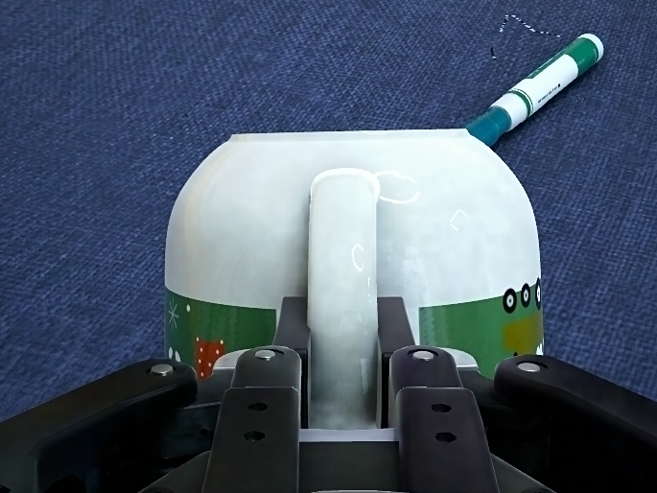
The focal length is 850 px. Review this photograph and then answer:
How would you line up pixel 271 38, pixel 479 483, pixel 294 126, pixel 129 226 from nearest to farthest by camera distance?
pixel 479 483 < pixel 129 226 < pixel 294 126 < pixel 271 38

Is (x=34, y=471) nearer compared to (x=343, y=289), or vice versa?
(x=34, y=471)

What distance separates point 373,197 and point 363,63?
0.310 m

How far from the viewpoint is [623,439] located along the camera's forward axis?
129 mm

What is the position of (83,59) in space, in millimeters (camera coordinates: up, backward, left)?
(109, -496, 143)

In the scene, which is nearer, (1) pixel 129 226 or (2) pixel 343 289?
(2) pixel 343 289

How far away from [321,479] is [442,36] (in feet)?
1.424

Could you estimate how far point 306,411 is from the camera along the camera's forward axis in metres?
0.168

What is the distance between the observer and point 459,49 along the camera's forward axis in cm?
50.2

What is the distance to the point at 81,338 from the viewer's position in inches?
13.51

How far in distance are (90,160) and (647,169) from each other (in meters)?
0.279

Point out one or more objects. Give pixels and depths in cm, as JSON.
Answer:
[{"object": "marker", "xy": [565, 59], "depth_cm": 46.0}]

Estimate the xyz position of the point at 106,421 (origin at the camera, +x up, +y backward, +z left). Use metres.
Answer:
(-0.028, -0.135, 0.035)

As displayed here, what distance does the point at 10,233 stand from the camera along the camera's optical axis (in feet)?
1.274

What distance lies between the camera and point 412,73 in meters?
0.484

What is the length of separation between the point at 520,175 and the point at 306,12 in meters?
0.196

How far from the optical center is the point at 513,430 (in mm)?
147

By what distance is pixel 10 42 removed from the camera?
51.0 centimetres
